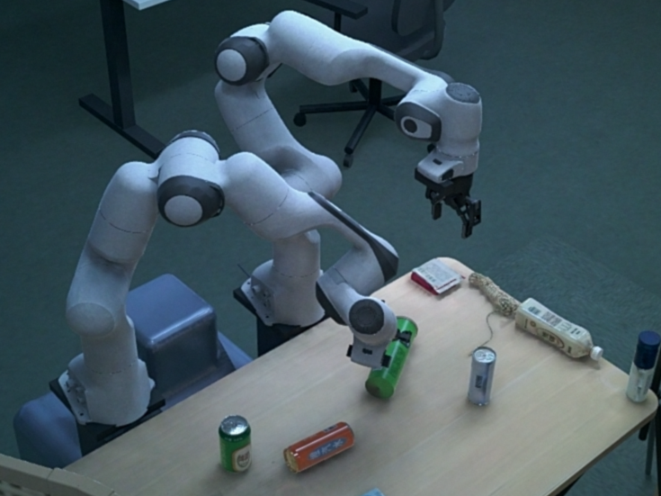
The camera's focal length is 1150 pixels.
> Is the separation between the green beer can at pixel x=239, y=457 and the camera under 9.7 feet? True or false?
True
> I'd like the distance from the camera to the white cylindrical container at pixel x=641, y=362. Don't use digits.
Eight feet
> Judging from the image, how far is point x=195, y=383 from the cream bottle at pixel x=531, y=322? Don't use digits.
Three feet
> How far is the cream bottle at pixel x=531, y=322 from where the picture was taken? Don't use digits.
Nine feet
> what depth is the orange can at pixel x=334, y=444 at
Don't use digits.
Eight feet
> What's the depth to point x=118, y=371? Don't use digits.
Eight feet
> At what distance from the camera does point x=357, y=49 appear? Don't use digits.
Eight feet
